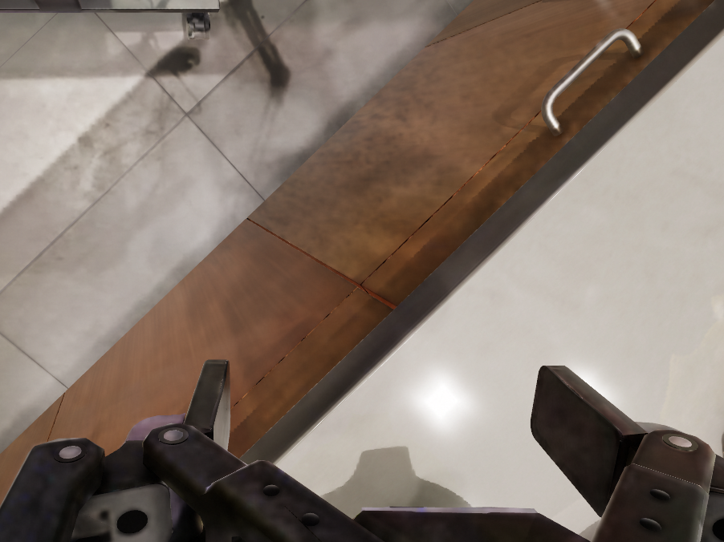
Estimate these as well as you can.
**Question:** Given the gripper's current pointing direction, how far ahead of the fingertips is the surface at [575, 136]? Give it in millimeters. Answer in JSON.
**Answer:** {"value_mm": 268}

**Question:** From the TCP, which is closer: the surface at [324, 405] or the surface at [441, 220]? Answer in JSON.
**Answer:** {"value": "surface at [324, 405]"}

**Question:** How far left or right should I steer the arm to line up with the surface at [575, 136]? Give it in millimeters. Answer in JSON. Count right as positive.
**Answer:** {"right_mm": 189}

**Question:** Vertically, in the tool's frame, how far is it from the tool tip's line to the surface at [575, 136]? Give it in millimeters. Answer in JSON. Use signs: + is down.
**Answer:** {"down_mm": -61}

